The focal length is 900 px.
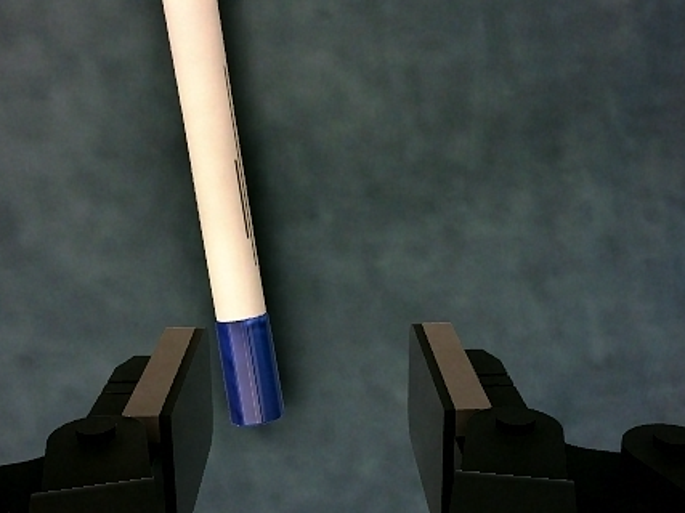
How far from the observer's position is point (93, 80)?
25.8 cm

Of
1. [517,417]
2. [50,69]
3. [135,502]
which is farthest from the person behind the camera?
[50,69]

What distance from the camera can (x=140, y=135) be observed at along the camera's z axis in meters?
0.260

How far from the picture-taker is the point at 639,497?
10.6 cm

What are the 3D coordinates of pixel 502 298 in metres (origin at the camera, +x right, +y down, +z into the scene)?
(0.048, 0.013, 0.267)

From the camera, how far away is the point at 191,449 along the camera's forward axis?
0.136m

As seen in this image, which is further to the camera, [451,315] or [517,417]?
[451,315]

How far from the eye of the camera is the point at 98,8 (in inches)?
10.09

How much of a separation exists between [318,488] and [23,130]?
0.136 m

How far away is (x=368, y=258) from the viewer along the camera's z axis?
26.5cm

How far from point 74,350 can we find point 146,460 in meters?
0.169

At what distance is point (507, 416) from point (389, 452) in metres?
0.162

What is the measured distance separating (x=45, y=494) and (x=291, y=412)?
0.593ft

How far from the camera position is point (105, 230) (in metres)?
0.262

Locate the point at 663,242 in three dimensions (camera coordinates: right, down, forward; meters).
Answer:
(0.096, -0.004, 0.267)

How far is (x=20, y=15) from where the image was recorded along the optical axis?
0.839 ft

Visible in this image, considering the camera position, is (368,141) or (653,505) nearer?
(653,505)
